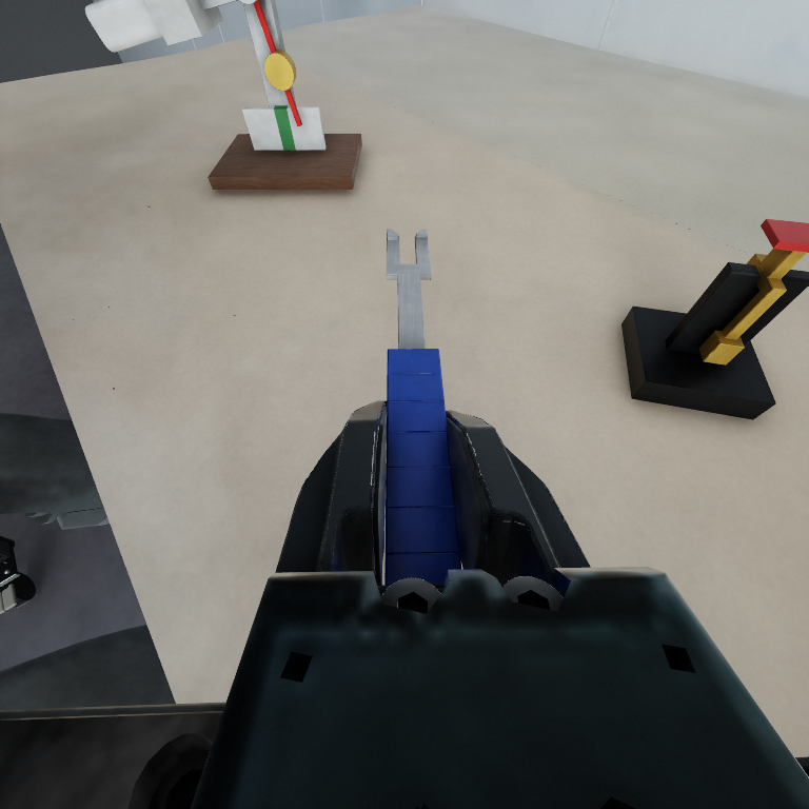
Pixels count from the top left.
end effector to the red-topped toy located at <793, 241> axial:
46 millimeters.
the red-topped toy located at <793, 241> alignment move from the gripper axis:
Right by 139 millimeters, then up by 42 millimeters.
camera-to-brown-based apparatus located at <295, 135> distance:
319 millimeters.
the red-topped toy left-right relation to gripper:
Right.
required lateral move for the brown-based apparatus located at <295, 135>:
Left.
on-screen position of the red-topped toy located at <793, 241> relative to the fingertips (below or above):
Above.
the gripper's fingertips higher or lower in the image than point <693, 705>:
Higher.
